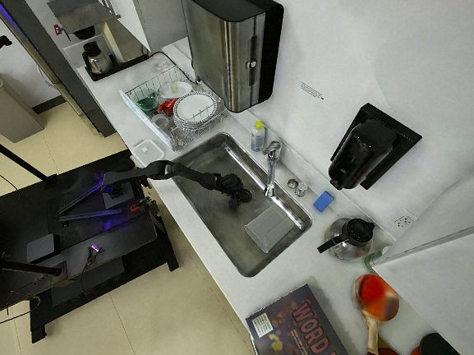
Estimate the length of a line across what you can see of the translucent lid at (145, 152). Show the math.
Real size ~ 18.7 cm
Edge pixels: (130, 158), (162, 146)
Apparent size = sqrt((162 - 130)**2 + (158 - 146)**2) = 34 px
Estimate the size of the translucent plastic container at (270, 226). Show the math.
Real size ~ 21.8 cm
Edge pixels: (253, 241), (286, 212)
Apparent size = sqrt((286 - 253)**2 + (241 - 212)**2) = 44 px
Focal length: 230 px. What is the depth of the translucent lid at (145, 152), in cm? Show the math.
Depth = focal length * real size / apparent size = 230 * 18.7 / 34 = 126.5 cm
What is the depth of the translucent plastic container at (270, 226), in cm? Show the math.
Depth = focal length * real size / apparent size = 230 * 21.8 / 44 = 114.0 cm
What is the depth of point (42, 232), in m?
1.140
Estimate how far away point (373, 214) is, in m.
0.906
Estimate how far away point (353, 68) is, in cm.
64.8
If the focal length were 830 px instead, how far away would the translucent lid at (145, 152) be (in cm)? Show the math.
Depth = focal length * real size / apparent size = 830 * 18.7 / 34 = 456.5 cm
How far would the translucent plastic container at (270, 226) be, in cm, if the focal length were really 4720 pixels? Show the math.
Depth = focal length * real size / apparent size = 4720 * 21.8 / 44 = 2338.5 cm
